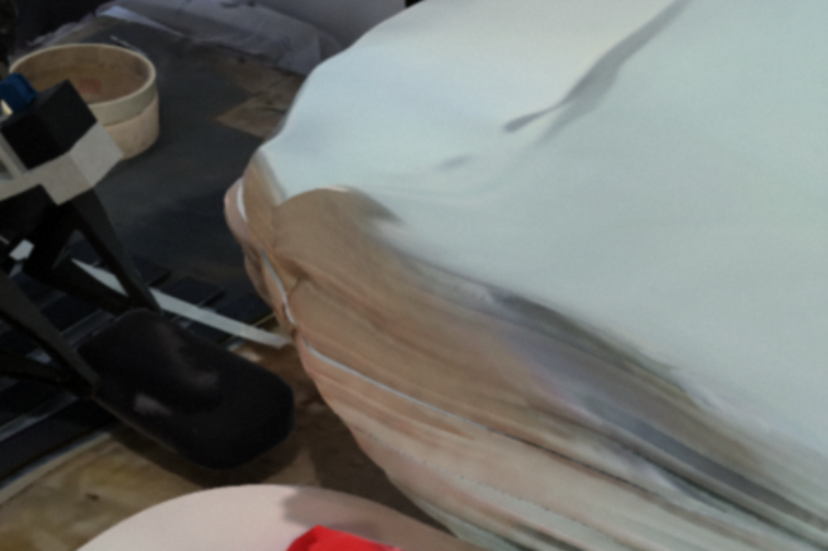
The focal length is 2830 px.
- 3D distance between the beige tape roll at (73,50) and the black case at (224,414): 0.44 meters.
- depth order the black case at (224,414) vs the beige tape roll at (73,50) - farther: The beige tape roll.
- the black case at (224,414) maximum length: 0.11 meters.
